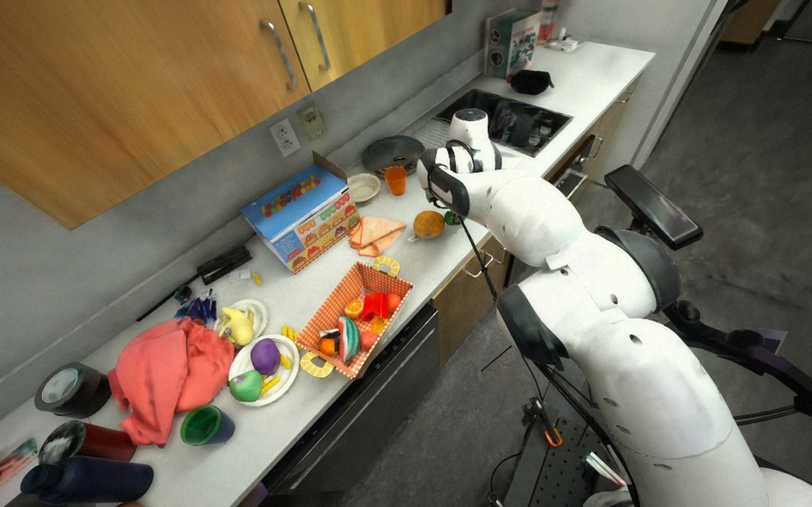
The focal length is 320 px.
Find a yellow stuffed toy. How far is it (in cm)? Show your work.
Position in the image: (231, 324)
Edge pixels: (234, 342), (235, 308)
Size in the image = sqrt((235 - 234)^2 + (342 - 308)^2) = 34 px
Real size ≈ 9.0 cm
Distance from the camera = focal length * real size / size in the image = 320 * 9.0 / 34 = 84.7 cm
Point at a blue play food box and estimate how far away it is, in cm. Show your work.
Position in the image: (315, 219)
Edge pixels: (266, 244), (347, 178)
Size in the image = sqrt((347 - 266)^2 + (244 - 178)^2) = 104 px
Real size ≈ 30.5 cm
Distance from the camera = focal length * real size / size in the image = 320 * 30.5 / 104 = 93.8 cm
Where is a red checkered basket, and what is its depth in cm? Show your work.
Position in the image: (324, 314)
Edge pixels: (314, 376), (400, 266)
Size in the image = sqrt((400 - 314)^2 + (376 - 266)^2) = 140 px
Real size ≈ 33.0 cm
Distance from the camera = focal length * real size / size in the image = 320 * 33.0 / 140 = 75.4 cm
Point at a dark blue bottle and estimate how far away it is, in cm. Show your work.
Position in the image: (135, 478)
Edge pixels: (58, 480), (153, 477)
Size in the image = sqrt((153 - 58)^2 + (480 - 477)^2) = 95 px
Real size ≈ 18.4 cm
Distance from the camera = focal length * real size / size in the image = 320 * 18.4 / 95 = 62.0 cm
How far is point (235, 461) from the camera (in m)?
0.709
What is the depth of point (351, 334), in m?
0.790
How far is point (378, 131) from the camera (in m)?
1.314
